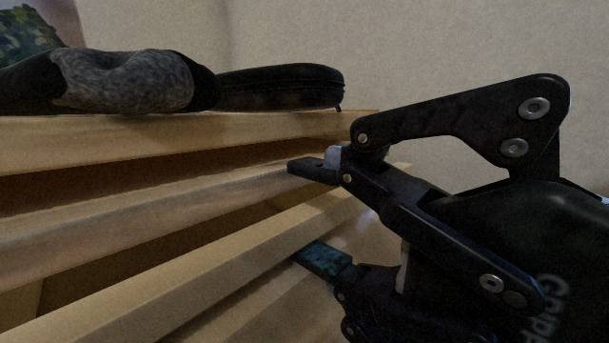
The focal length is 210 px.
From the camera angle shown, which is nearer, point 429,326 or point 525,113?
point 525,113

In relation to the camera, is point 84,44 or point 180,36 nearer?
point 84,44

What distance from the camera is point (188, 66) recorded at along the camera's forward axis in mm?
105

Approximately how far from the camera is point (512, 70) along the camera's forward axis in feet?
0.85

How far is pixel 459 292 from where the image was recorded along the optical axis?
0.242 ft

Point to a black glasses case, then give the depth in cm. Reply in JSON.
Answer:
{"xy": [315, 94], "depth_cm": 15.5}

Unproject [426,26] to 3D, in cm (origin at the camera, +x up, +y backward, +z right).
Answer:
(21.3, -31.1, 18.0)

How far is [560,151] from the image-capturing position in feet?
0.81

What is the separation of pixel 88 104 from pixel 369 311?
157mm

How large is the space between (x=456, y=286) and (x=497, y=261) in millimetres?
19

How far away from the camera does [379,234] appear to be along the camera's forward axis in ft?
0.74

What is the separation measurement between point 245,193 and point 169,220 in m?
0.04

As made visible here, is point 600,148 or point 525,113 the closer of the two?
point 525,113

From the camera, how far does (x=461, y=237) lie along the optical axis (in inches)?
2.63

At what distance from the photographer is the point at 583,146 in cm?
23.4

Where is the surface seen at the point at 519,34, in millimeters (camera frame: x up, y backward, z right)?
(162, -252, 255)

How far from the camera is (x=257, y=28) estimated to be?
56.6 centimetres
